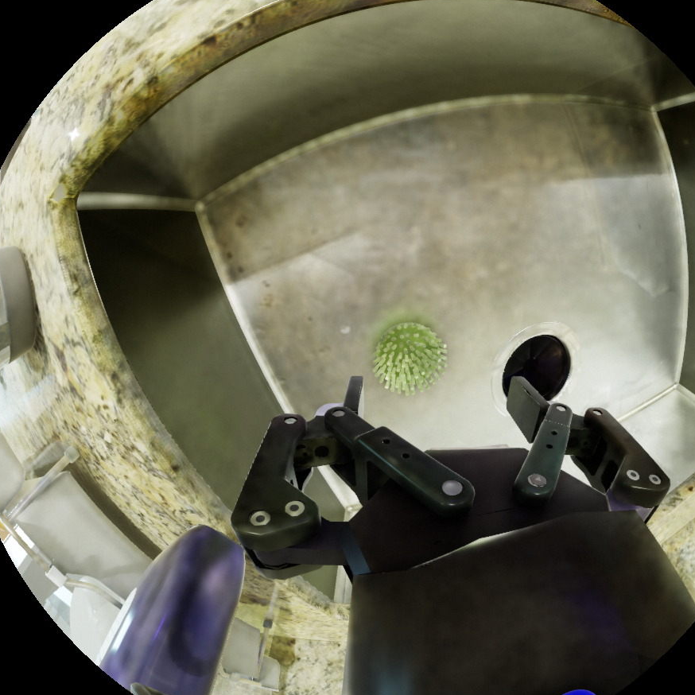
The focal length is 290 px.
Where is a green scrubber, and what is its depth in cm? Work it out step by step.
Position in the image: (411, 343)
Opposite edges: (385, 387), (432, 332)
Size in pixels = √((432 − 385)² + (387 − 332)²) = 72 px
True size ≈ 5.9 cm
Depth = focal length × true size / size in pixels = 290 × 5.9 / 72 = 23.8 cm
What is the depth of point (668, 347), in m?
0.242
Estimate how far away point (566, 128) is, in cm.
16.6
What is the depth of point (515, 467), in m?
0.080
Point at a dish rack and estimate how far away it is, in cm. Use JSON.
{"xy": [116, 546], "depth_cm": 12.2}
